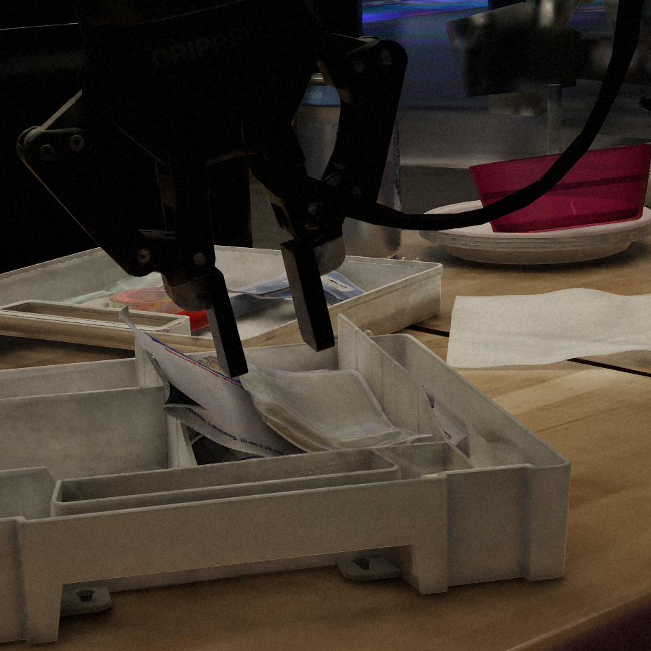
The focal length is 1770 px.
Input: What's the distance from my viewpoint to the plastic packet seen at 279,288? (in cm)
Output: 97.9 cm.
Input: What is the direct line distance between the point at 150,38 and the plastic packet seen at 279,288? (in cm)
Output: 41.1 cm.
Input: Hey, which is nearer the camera, the white paper sheet seen at 493,321 or the point at 132,378?
Output: The point at 132,378.
Input: How far apart, point to point, are the white paper sheet seen at 493,321 and the point at 207,539? (in cm)
Output: 43.6 cm.
Input: Compare the depth of the point at 482,465 and the point at 237,3. Which is farther?
Output: The point at 482,465.
